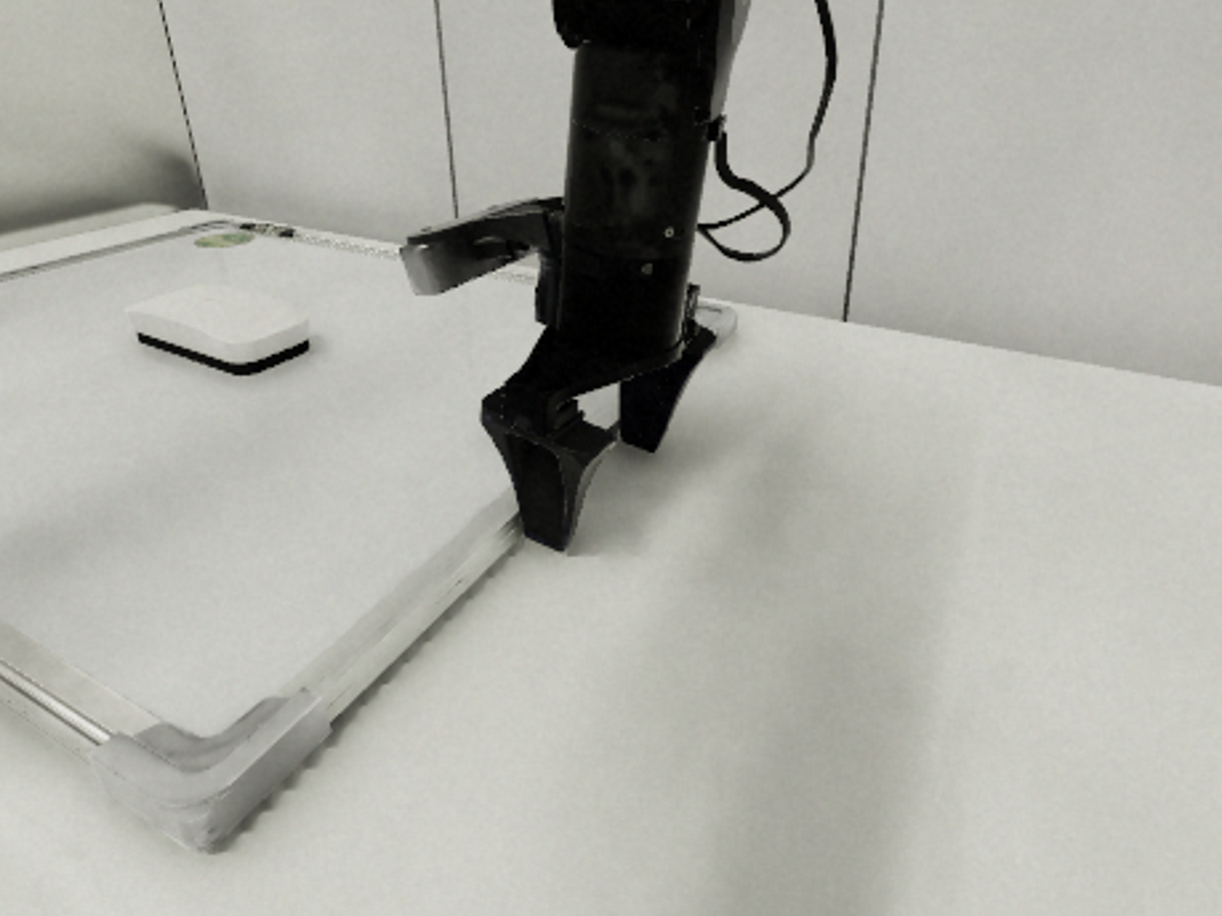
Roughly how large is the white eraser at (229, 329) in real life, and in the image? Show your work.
Real size ≈ 12.6 cm
Opposite edges: (130, 304), (308, 349)
Size in pixels = √((308 − 130)² + (349 − 304)²) = 184 px
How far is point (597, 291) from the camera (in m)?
0.301
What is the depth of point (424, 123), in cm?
74.2
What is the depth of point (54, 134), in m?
0.773
